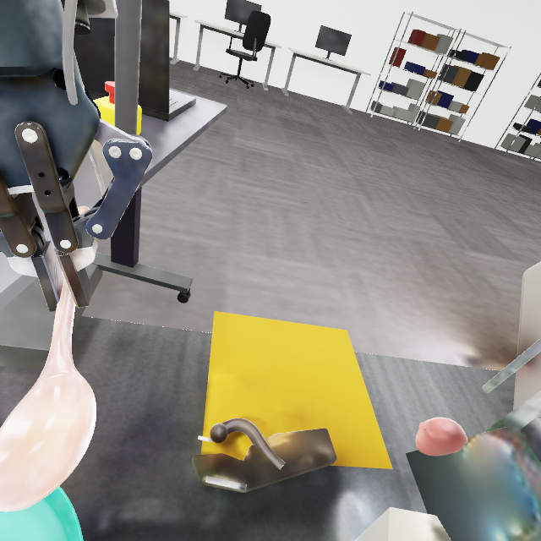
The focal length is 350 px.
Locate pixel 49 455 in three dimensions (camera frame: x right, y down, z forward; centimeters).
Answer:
(-9.3, 7.8, 14.9)

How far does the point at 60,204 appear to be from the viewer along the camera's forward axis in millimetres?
181

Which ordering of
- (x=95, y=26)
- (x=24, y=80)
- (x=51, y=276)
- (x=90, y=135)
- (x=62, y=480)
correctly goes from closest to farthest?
(x=62, y=480), (x=24, y=80), (x=90, y=135), (x=51, y=276), (x=95, y=26)

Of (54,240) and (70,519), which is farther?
(70,519)

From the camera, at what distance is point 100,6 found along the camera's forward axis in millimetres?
219

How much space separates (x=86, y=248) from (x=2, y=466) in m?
0.11

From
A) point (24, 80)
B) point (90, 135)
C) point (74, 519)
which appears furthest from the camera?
point (74, 519)

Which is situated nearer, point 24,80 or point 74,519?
point 24,80

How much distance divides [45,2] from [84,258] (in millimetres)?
122

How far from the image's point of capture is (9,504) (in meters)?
0.13

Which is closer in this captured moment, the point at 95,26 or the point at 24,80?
the point at 24,80

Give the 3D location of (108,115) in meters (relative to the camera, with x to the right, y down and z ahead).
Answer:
(-0.301, -0.289, 0.655)

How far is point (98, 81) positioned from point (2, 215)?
798 mm

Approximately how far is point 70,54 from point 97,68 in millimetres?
809

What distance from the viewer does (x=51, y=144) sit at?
0.17 m

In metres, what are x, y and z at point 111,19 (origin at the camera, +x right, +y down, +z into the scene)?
(-0.322, -0.508, 0.711)

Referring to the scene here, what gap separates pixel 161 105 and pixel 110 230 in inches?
29.51

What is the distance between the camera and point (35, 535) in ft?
0.76

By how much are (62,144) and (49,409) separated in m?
0.13

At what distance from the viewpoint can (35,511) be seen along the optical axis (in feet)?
0.80

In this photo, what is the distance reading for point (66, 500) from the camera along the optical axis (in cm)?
23.5

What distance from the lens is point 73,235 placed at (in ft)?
0.64

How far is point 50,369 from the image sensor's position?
0.18 meters
